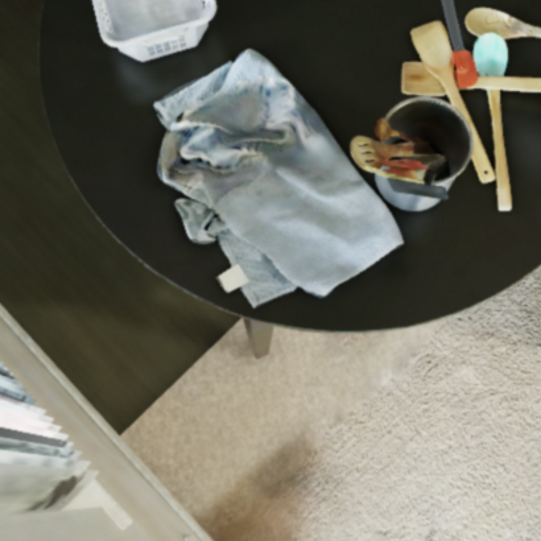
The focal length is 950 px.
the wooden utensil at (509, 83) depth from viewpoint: 1.59 meters
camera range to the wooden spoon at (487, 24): 1.64 meters
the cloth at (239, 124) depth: 1.60 meters
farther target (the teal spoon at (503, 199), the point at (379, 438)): the point at (379, 438)
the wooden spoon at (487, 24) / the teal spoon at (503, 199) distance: 0.32 meters
